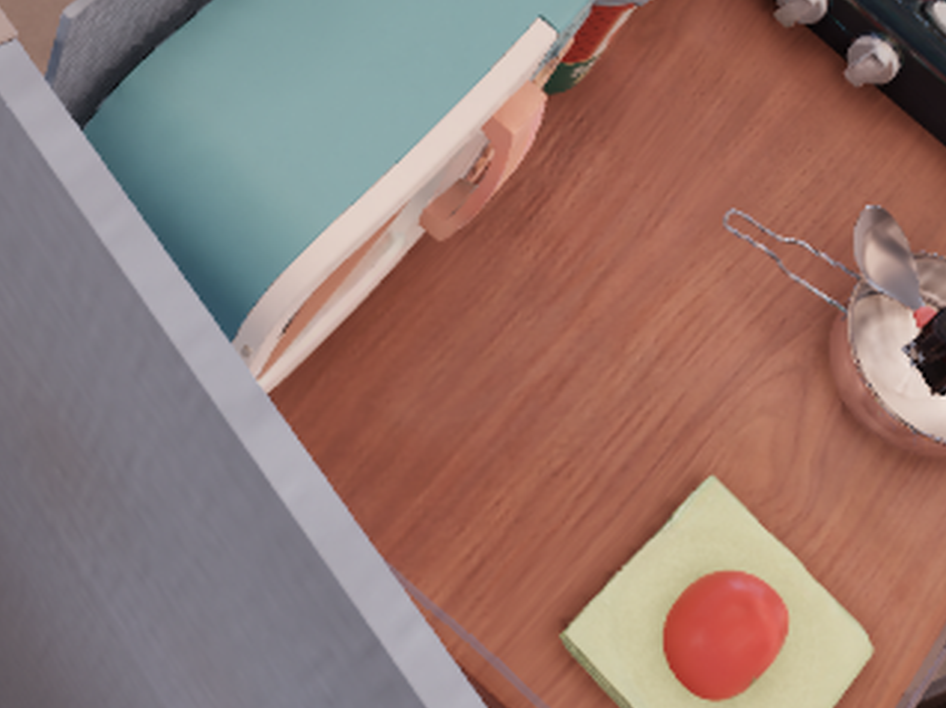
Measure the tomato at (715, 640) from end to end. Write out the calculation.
True span ~ 5.5 cm
Edges: (678, 678), (770, 586)
Span in the image = sqrt((770 - 678)**2 + (678 - 586)**2) = 130 px
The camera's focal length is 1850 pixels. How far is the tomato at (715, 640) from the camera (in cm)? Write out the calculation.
Depth = focal length * true span / span in the image = 1850 * 5.5 / 130 = 78.3 cm
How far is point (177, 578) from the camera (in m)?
0.657
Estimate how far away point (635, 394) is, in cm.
83.3
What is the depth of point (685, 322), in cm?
86.0
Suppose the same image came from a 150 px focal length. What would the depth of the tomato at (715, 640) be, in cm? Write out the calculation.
Depth = focal length * true span / span in the image = 150 * 5.5 / 130 = 6.3 cm
